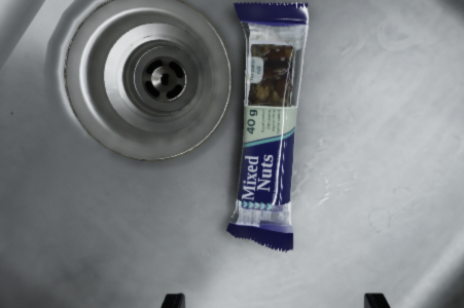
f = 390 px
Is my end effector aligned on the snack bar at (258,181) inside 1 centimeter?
No
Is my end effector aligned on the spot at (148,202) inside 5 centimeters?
No
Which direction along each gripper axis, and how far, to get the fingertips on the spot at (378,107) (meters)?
The TCP reaches the spot at (378,107) after a tool-frame translation of 0.073 meters to the right, 0.069 meters up and 0.116 meters forward.
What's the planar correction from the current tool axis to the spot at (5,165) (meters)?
Go 0.181 meters to the left and 0.029 meters up.
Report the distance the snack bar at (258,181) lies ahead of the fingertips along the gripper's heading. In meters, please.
It's 0.097 meters.
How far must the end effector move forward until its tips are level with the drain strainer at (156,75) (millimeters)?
About 173 millimeters along the axis.
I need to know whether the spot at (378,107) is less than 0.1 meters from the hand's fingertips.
No
